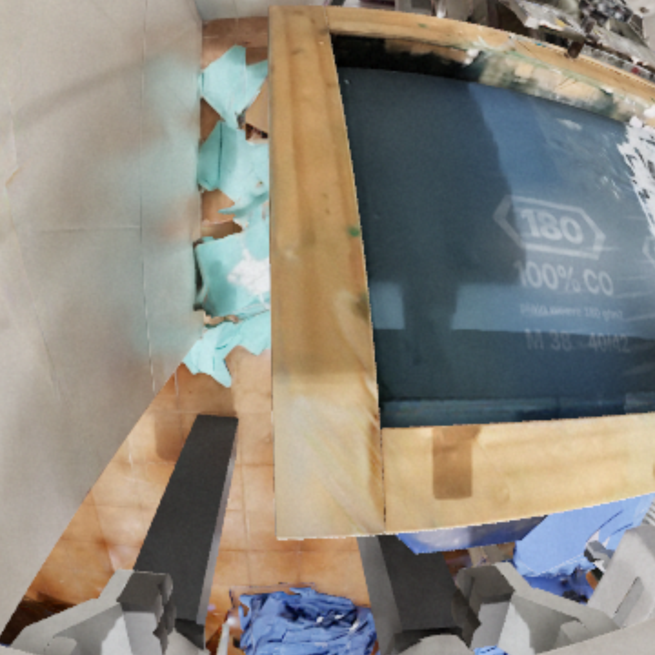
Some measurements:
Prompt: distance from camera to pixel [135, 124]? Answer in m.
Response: 0.650 m

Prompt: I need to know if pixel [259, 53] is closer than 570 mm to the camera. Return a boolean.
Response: false

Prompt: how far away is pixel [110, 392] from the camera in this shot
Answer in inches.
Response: 22.3 in

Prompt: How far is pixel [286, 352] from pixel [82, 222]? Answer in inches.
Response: 18.2 in

